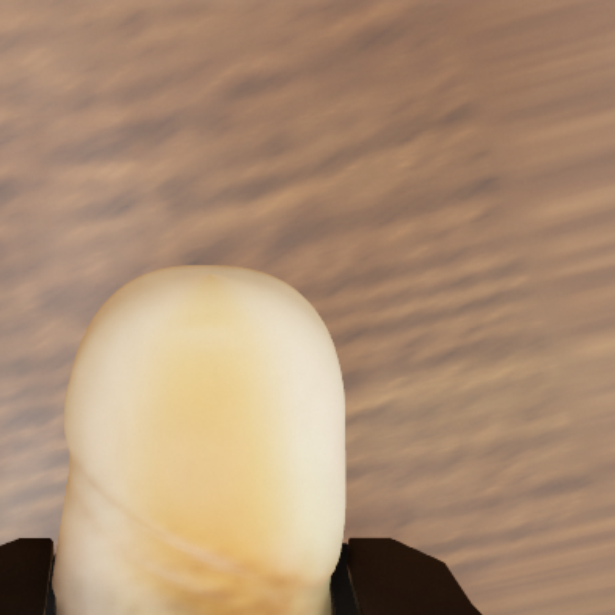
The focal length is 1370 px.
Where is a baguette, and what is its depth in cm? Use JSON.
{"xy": [221, 363], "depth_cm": 13.9}
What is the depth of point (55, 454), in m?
0.216
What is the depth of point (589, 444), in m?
0.215
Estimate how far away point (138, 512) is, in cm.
14.1
